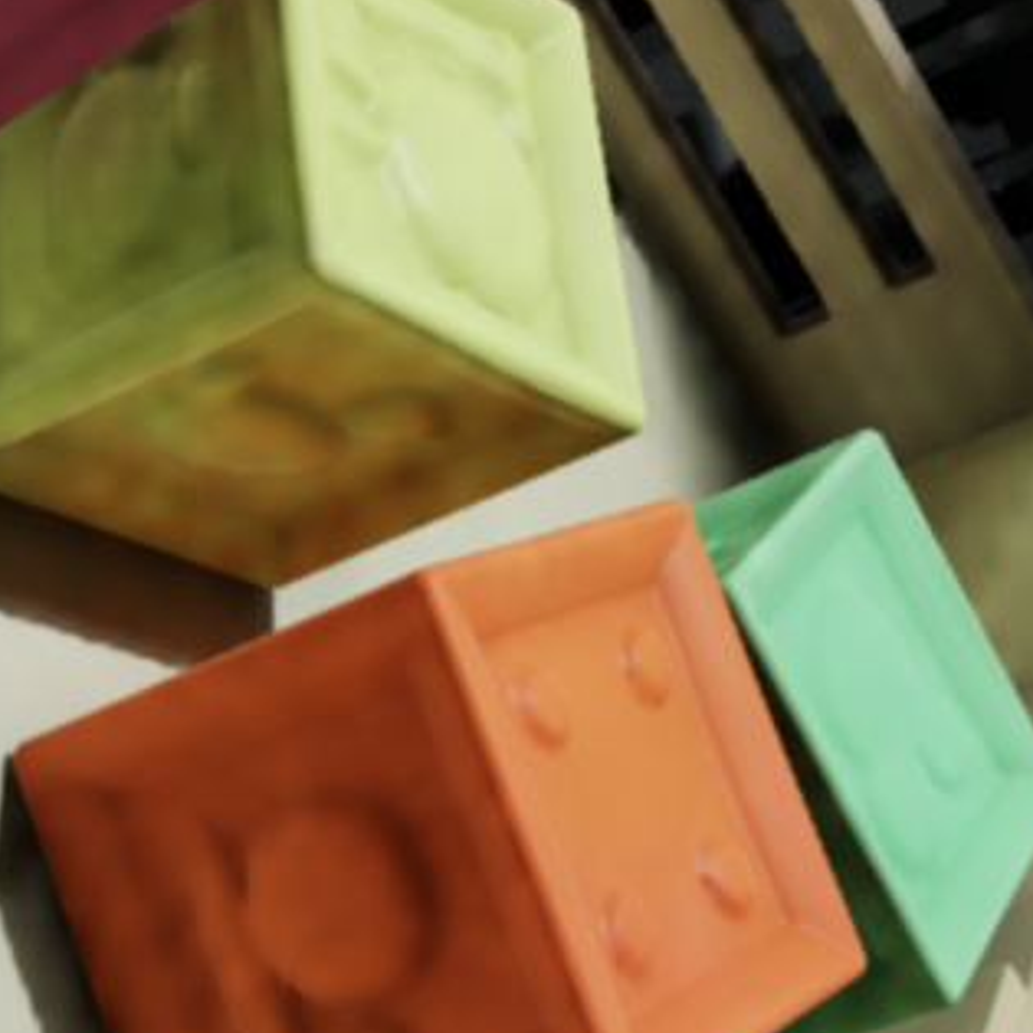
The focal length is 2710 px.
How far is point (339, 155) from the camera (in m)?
0.260
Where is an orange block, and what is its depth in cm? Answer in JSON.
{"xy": [427, 913], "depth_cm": 24.5}
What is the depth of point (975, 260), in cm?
40.5
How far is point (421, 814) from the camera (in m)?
0.246
